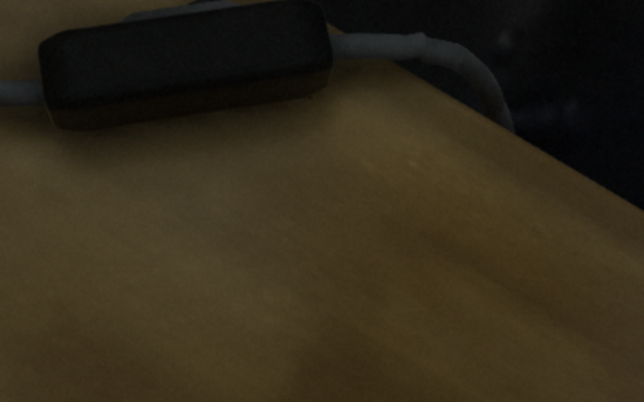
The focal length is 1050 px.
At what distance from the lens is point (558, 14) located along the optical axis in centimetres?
109.6

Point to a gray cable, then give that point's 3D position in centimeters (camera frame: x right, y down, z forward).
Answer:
(449, 57), at (3.0, -3.4, 25.1)

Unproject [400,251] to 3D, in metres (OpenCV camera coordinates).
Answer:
(0.018, 0.012, 0.242)

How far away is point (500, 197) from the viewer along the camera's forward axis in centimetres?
24.8

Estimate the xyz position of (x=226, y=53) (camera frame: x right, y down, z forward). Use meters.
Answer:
(-0.021, -0.032, 0.228)

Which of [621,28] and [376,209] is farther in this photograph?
[621,28]

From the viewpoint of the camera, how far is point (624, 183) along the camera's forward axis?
1.052 m

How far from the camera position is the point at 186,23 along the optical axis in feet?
0.752

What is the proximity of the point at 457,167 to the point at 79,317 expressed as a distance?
94 mm

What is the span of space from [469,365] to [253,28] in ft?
0.293

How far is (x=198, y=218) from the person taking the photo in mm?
240

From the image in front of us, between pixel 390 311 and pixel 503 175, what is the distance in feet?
0.141

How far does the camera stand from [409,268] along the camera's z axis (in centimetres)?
24.1

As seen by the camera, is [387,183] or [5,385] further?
[387,183]

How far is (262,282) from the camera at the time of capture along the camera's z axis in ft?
0.778

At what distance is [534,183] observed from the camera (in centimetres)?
25.0

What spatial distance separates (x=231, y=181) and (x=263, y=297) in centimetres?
2.8

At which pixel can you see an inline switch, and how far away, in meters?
(240, 56), 0.228 meters
